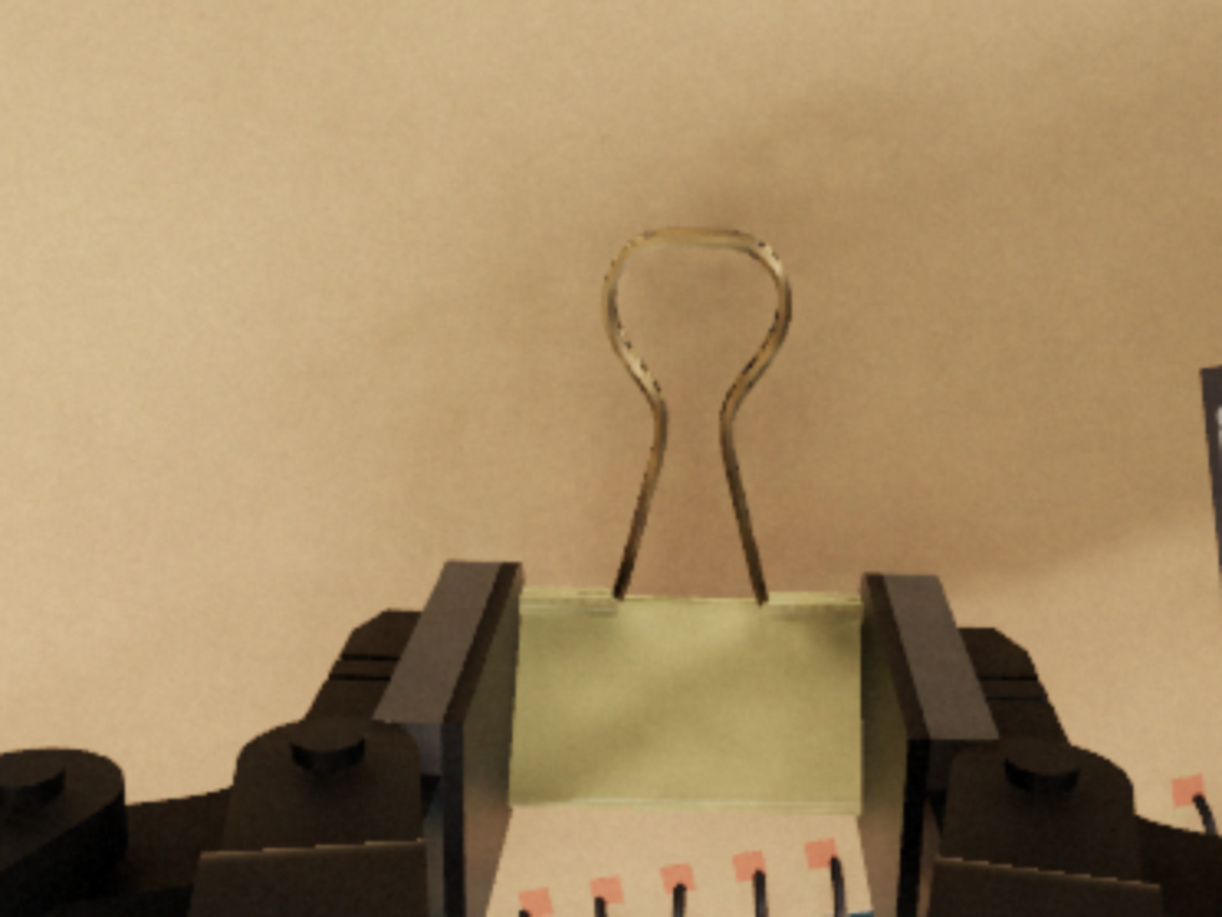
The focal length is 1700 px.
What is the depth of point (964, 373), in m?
0.18
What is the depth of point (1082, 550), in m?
0.19
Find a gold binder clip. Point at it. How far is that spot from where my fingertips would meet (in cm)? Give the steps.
Where the fingertips would meet: at (688, 693), depth ≈ 15.4 cm
Gold binder clip: at (579, 737), depth ≈ 15.2 cm
Ahead = object depth - fingertip depth = 15.2 - 15.4 = -0.2 cm
Right of the fingertips ≈ -1.0 cm
Down from the fingertips ≈ 0.4 cm
Distance = sqrt(ahead^2 + right^2 + down^2) = sqrt((-0.2)^2 + (-1.0)^2 + 0.4^2) = 1.1 cm
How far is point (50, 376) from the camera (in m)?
0.18
